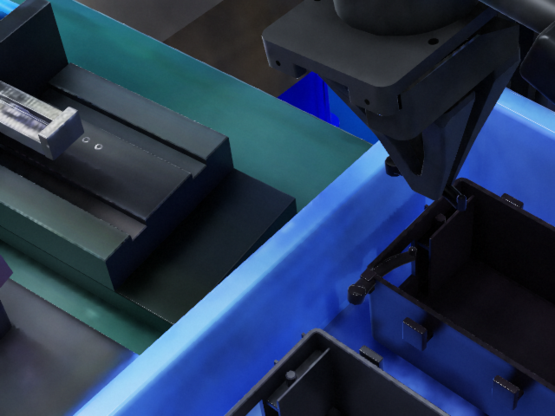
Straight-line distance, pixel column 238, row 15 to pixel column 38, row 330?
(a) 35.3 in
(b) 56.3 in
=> (a)
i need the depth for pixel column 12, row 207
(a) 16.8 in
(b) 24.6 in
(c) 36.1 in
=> (b)
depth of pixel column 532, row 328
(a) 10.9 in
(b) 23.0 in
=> (b)
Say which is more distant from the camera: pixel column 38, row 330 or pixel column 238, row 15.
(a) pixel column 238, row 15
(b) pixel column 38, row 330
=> (a)
